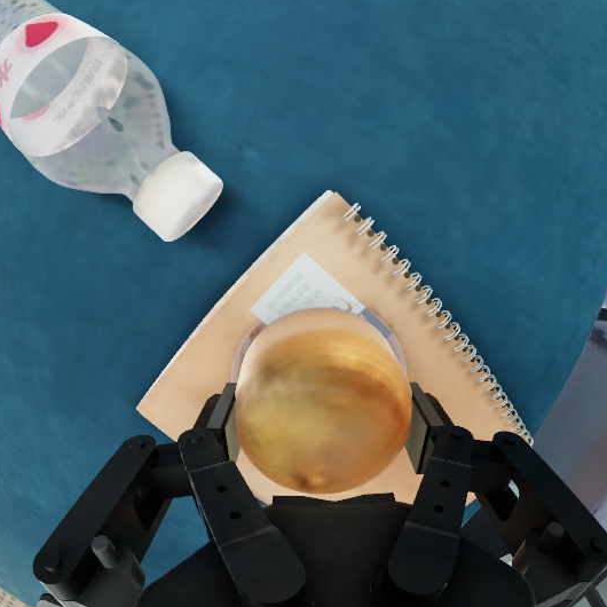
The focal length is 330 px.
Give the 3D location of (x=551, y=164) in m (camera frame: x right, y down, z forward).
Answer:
(0.137, -0.083, 0.139)

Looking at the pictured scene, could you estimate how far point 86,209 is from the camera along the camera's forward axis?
14.2 cm

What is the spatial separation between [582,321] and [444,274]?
0.111 metres

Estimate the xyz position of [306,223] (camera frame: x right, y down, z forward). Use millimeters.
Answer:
(1, -34, 140)

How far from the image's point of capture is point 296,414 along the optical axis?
0.348 ft

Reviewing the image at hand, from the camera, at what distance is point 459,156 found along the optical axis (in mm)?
140

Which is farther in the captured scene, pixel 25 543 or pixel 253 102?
pixel 25 543

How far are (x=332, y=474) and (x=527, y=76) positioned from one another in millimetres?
228

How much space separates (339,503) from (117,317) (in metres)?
0.143

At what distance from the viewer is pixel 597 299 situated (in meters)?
0.156

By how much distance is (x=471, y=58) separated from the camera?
0.416 feet

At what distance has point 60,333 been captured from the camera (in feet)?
0.513

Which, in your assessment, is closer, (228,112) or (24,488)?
(228,112)

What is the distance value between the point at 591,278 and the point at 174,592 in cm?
24.6

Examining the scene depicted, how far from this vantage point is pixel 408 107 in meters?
0.135

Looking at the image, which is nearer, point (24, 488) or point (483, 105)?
point (483, 105)

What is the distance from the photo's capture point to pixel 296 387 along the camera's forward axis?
106mm
